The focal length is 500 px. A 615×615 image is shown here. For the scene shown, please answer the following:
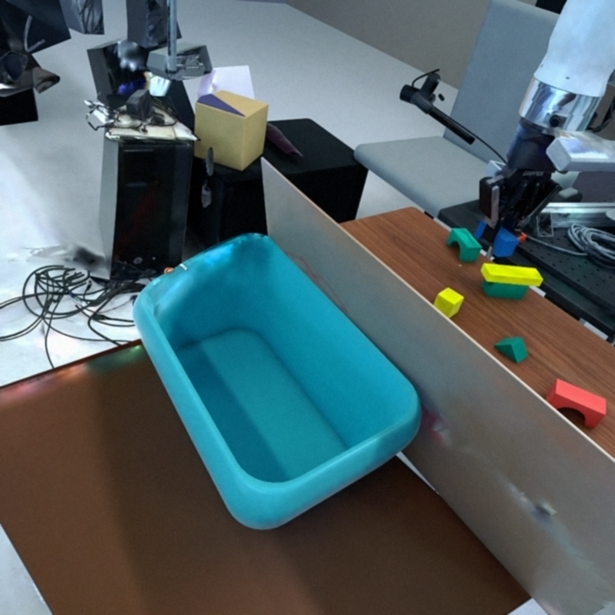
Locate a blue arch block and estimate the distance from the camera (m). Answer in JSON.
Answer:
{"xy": [505, 238], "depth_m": 0.753}

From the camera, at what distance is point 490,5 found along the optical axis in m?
1.832

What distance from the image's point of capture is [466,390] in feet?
1.649

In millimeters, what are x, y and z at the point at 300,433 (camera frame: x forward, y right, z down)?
(701, -10, 175)

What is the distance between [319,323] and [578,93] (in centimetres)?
42.8

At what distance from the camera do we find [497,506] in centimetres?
55.3

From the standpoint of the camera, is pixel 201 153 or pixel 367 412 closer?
pixel 367 412

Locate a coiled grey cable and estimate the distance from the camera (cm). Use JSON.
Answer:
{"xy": [585, 246], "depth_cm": 98.9}

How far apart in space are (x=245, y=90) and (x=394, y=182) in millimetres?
653

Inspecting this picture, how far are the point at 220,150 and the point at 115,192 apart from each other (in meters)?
0.370

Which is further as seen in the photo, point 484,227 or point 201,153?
point 201,153

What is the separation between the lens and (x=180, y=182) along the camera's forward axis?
1.644 metres

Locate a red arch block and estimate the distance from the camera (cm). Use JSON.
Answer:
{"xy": [558, 390], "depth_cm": 61.7}

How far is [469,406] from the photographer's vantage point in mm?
510

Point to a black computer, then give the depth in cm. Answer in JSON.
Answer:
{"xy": [137, 195], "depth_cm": 162.1}

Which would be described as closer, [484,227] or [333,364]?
[333,364]

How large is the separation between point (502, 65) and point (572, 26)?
1.450m

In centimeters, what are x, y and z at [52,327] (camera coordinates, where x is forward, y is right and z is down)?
(159.2, -80.4, 6.3)

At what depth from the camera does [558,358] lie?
713mm

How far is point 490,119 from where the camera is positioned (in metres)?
1.946

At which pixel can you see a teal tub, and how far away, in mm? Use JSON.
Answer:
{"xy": [249, 330], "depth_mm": 850}

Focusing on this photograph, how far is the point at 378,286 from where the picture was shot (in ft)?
1.828
